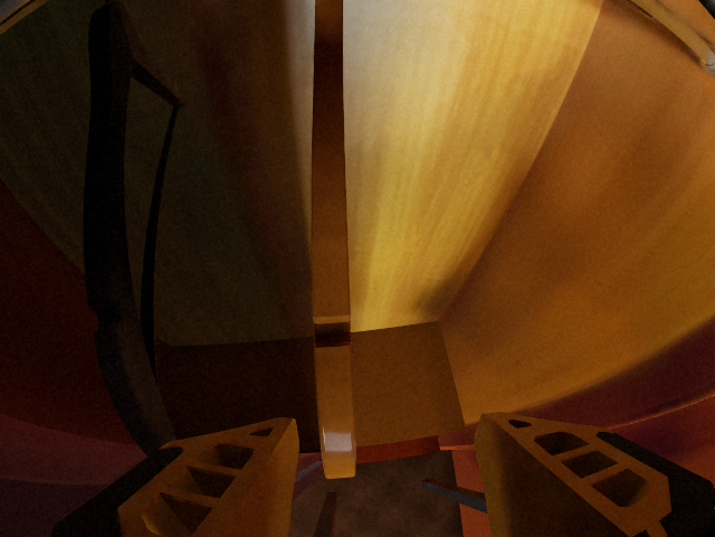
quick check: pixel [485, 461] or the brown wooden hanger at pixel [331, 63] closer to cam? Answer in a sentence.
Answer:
Of pixel [485, 461] and the brown wooden hanger at pixel [331, 63], nearest the camera position is pixel [485, 461].
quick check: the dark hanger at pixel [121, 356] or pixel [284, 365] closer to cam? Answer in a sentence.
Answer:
Of the dark hanger at pixel [121, 356] and pixel [284, 365], nearest the camera position is the dark hanger at pixel [121, 356].
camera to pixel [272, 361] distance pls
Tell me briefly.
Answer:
Pixel [272, 361] sits 117.5 cm from the camera.
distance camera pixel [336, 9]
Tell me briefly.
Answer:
Pixel [336, 9] is at a depth of 12.2 cm.
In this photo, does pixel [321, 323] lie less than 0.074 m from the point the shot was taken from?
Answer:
no
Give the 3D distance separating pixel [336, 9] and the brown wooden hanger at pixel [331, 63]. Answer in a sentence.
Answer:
The vector from pixel [336, 9] to the brown wooden hanger at pixel [331, 63] has a length of 3.3 cm.
